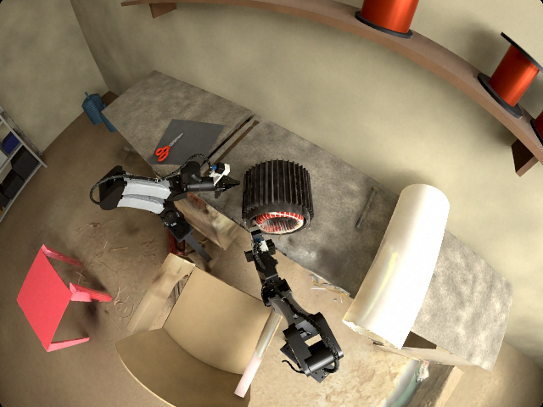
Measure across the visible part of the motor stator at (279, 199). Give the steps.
Physical span ≈ 23.9 cm
Endpoints: (242, 199), (312, 199)
Span in the image = 312 - 242 = 70 px
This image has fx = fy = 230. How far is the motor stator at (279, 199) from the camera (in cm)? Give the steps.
Distance = focal length · physical span / span in the image = 230 · 23.9 / 70 = 78.5 cm
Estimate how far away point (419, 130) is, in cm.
73.8
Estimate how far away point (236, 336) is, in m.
1.005
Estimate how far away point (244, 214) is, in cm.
78.3
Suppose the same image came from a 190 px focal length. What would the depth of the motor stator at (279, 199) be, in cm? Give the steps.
Distance = focal length · physical span / span in the image = 190 · 23.9 / 70 = 64.9 cm
